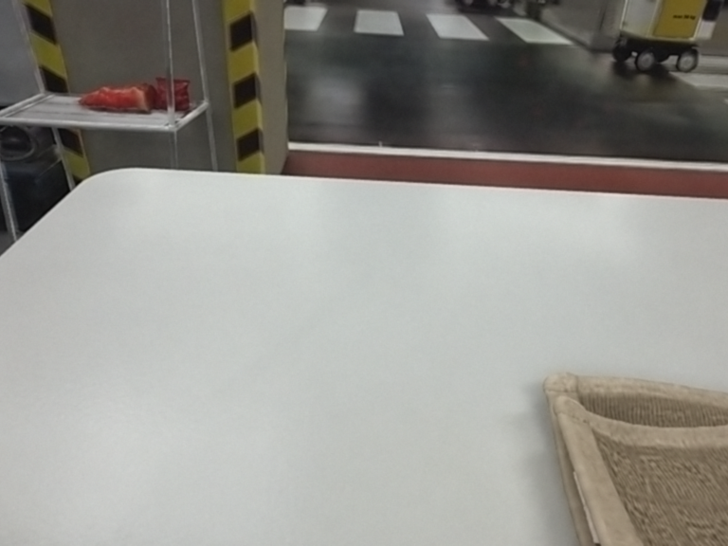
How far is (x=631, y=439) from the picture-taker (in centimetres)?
25.4

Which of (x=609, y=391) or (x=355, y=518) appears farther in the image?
(x=609, y=391)

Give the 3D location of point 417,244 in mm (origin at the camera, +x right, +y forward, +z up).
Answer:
(39, 412, 21)

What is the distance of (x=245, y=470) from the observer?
0.788 ft

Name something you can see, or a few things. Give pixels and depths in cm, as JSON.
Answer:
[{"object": "rack", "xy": [47, 115], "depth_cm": 167.0}, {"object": "snack bag", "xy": [109, 96], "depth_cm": 170.6}]

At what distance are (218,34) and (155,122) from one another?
1.295ft

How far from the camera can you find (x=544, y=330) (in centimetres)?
33.2

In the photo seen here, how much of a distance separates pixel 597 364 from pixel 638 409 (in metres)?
0.042

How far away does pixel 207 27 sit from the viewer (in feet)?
5.953

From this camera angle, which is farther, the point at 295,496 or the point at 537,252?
the point at 537,252

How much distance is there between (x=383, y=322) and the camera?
33.1 centimetres

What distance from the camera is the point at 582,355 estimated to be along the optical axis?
0.314m

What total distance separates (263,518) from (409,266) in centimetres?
20.4

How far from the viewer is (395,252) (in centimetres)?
40.1

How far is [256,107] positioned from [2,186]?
2.645ft

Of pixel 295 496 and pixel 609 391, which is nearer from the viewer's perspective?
pixel 295 496

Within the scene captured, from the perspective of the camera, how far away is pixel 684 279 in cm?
38.8

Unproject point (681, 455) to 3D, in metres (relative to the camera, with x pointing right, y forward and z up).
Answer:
(0.140, 0.247, -0.081)
